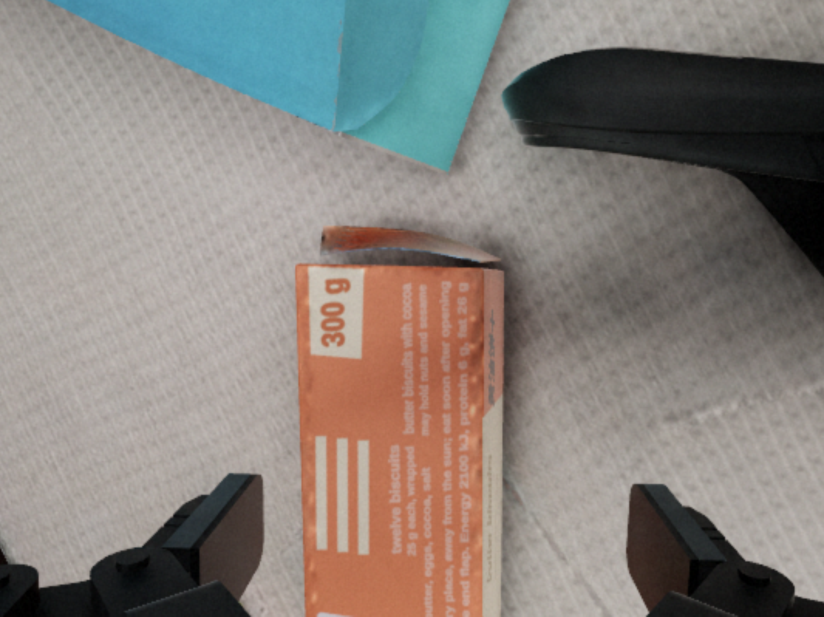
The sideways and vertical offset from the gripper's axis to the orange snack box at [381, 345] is 2.9 cm to the left and 1.8 cm up.
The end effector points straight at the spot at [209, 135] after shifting 12.4 cm to the left and 11.4 cm up.
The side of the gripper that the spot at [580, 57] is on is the right.
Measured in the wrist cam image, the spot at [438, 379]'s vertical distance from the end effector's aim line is 0.4 cm up.
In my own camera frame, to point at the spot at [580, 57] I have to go up.
